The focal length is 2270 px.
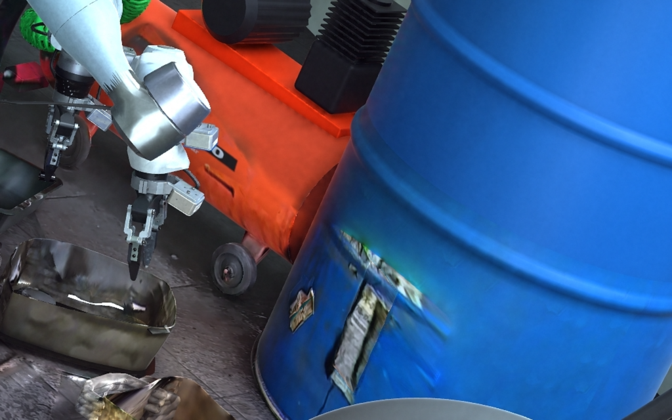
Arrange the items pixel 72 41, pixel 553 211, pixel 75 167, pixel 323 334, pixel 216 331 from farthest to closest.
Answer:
pixel 75 167 > pixel 216 331 > pixel 323 334 > pixel 553 211 > pixel 72 41

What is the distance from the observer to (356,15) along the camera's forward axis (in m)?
3.886

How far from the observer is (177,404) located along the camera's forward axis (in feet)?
11.217

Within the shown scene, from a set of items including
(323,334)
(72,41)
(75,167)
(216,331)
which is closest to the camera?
(72,41)

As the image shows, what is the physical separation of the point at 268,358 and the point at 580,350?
0.545m

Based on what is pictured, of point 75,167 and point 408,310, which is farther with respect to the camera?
point 75,167

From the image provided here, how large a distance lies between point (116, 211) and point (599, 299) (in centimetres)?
106.4

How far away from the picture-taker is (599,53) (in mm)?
3274

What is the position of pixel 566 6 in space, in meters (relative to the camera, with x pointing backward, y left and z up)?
(-3.276, -0.333, 0.294)

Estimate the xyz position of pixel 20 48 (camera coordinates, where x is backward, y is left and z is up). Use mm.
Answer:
(-4633, 645, 329)

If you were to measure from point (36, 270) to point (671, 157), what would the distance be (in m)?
1.037

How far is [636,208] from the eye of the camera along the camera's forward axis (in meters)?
3.363

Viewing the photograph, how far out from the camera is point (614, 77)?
3280mm

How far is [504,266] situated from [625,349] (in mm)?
255

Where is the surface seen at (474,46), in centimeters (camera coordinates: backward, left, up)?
(-336.9, -20.6, 24.2)

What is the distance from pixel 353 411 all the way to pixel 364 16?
1282 mm

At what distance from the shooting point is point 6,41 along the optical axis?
4.267 metres

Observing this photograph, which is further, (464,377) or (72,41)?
(464,377)

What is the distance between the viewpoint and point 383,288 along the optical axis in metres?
3.492

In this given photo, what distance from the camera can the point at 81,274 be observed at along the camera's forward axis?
3.660 metres

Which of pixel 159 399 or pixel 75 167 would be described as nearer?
pixel 159 399

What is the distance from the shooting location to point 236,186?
3915 mm

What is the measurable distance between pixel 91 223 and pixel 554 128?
103.6 cm
